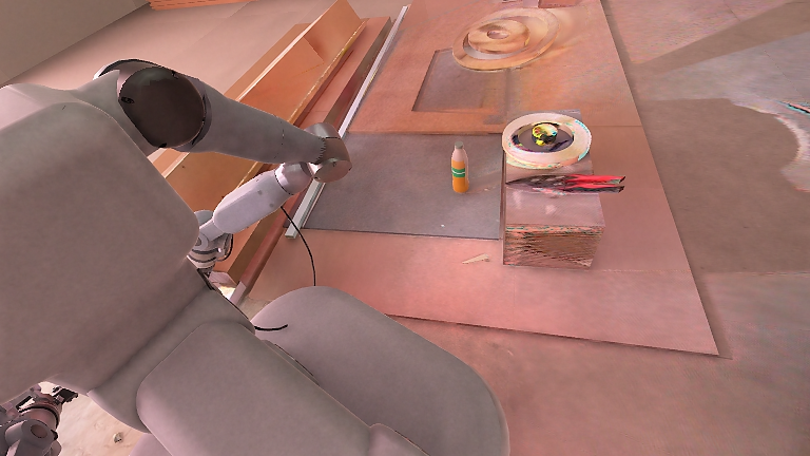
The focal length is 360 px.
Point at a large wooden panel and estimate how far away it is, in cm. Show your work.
Pixel: (273, 83)
Opposite edges: (288, 47), (323, 82)
Span in pixels = √((323 − 288)² + (82 − 47)²) = 49 px
Physical span ≈ 22.9 cm
Distance = focal length × physical span ÷ span in pixels = 360 × 22.9 ÷ 49 = 168.2 cm
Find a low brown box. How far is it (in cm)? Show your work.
Pixel: (529, 238)
Opposite edges: (503, 210), (602, 210)
Span in pixels = 602 − 503 = 99 px
Physical span ≈ 24.1 cm
Distance = focal length × physical span ÷ span in pixels = 360 × 24.1 ÷ 99 = 87.6 cm
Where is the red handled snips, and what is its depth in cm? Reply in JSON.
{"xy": [557, 184], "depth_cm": 97.7}
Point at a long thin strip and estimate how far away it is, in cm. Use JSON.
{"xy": [363, 88], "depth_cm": 186.4}
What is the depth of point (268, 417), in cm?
45.6
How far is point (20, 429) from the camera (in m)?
0.538
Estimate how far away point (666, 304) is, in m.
0.922
